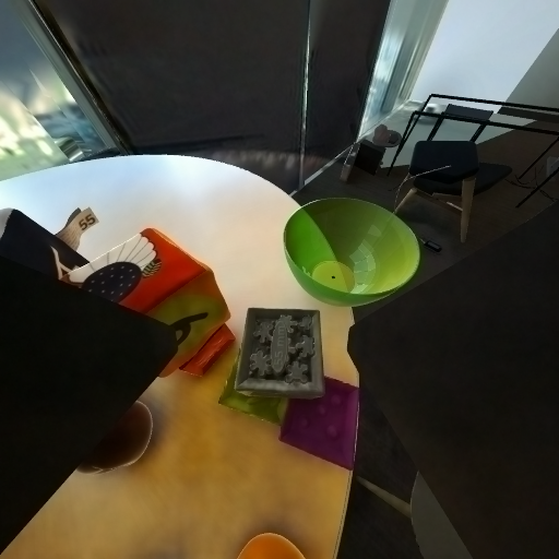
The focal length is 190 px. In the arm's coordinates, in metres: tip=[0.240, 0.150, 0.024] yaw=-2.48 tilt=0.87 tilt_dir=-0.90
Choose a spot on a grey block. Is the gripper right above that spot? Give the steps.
Grey block: at (283, 359)
Spot straight below the gripper: (269, 361)
Error right in the image ≈ 0.009 m
Error up in the image ≈ 0.002 m
Image right, in the arm's axes = (cos(yaw), sin(yaw)) = (cos(-2.48), sin(-2.48)) = (-0.789, -0.614)
Image up, in the arm's axes = (-sin(yaw), cos(yaw)) = (0.614, -0.789)
Move = error right × image right + error up × image up = 0.009 × (-0.789, -0.614) + 0.002 × (0.614, -0.789) = (-0.006, -0.007) m
Target = tip + move = (0.240, 0.150) + (-0.006, -0.007) = (0.234, 0.143) m
Length of the move = √((-0.006)² + (-0.007)²) = 0.009 m
Lined up (within 0.02 m)? 0.009 < 0.02, so yes
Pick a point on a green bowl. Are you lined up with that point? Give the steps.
Green bowl: at (352, 259)
Spot straight below the gripper: (269, 361)
Error right in the image ≈ 0.118 m
Error up in the image ≈ 0.166 m
Image right, in the arm's axes = (cos(yaw), sin(yaw)) = (cos(-2.48), sin(-2.48)) = (-0.789, -0.614)
Image up, in the arm's axes = (-sin(yaw), cos(yaw)) = (0.614, -0.789)
Move = error right × image right + error up × image up = 0.118 × (-0.789, -0.614) + 0.166 × (0.614, -0.789) = (0.009, -0.203) m
Target = tip + move = (0.240, 0.150) + (0.009, -0.203) = (0.249, -0.053) m
Length of the move = √(0.009² + (-0.203)²) = 0.203 m
Lined up (within 0.02 m)? 0.203 ≥ 0.02, so no
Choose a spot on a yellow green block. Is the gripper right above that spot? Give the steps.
Yellow green block: at (257, 407)
Spot straight below the gripper: (269, 361)
Error right in the image ≈ -0.013 m
Error up in the image ≈ -0.024 m
Image right, in the arm's axes = (cos(yaw), sin(yaw)) = (cos(-2.48), sin(-2.48)) = (-0.789, -0.614)
Image up, in the arm's axes = (-sin(yaw), cos(yaw)) = (0.614, -0.789)
Move = error right × image right + error up × image up = -0.013 × (-0.789, -0.614) + (-0.024) × (0.614, -0.789) = (-0.004, 0.027) m
Target = tip + move = (0.240, 0.150) + (-0.004, 0.027) = (0.236, 0.177) m
Length of the move = √((-0.004)² + 0.027²) = 0.027 m
Lined up (within 0.02 m)? 0.027 ≥ 0.02, so no
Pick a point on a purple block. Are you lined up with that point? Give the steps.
Purple block: at (319, 426)
Spot straight below the gripper: (269, 361)
Error right in the image ≈ 0.037 m
Error up in the image ≈ -0.037 m
Image right, in the arm's axes = (cos(yaw), sin(yaw)) = (cos(-2.48), sin(-2.48)) = (-0.789, -0.614)
Image up, in the arm's axes = (-sin(yaw), cos(yaw)) = (0.614, -0.789)
Move = error right × image right + error up × image up = 0.037 × (-0.789, -0.614) + (-0.037) × (0.614, -0.789) = (-0.052, 0.006) m
Target = tip + move = (0.240, 0.150) + (-0.052, 0.006) = (0.188, 0.156) m
Length of the move = √((-0.052)² + 0.006²) = 0.052 m
Lined up (within 0.02 m)? 0.052 ≥ 0.02, so no
